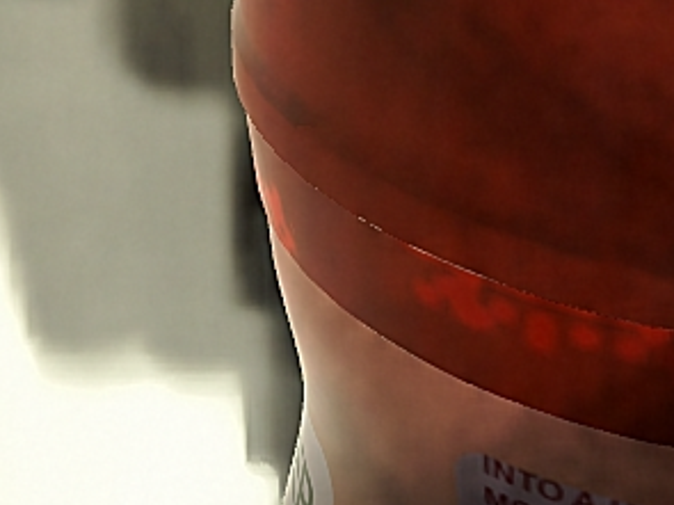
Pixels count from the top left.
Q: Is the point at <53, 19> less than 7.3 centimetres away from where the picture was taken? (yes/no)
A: No.
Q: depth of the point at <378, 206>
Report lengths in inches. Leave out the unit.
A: 3.5
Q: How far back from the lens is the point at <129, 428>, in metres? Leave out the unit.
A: 0.188
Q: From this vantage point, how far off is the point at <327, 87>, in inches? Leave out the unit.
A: 3.5
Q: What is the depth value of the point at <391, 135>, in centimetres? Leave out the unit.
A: 8.6
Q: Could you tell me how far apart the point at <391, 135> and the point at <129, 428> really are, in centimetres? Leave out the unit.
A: 11.0
